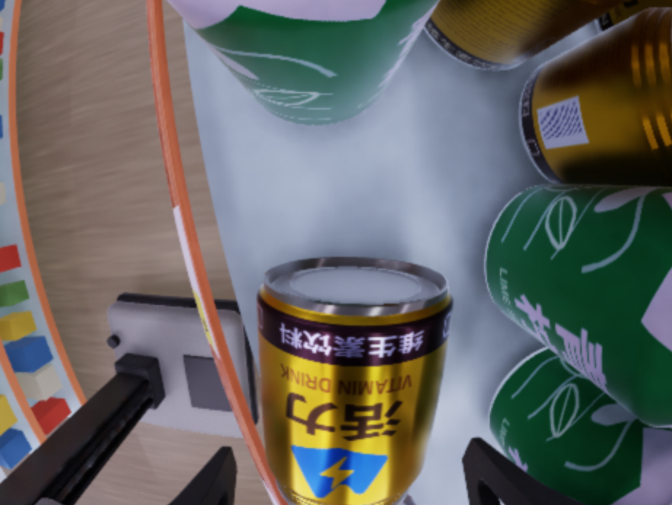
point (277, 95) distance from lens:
9.1 centimetres.
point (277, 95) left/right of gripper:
Left.
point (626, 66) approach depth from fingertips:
0.7 centimetres.
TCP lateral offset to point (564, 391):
Right by 9.0 centimetres.
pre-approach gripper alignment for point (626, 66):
Right by 7.8 centimetres and up by 12.7 centimetres.
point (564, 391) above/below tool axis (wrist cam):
Up by 0.5 centimetres.
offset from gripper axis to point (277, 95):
Left by 2.3 centimetres and up by 11.0 centimetres.
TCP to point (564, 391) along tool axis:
1.3 centimetres.
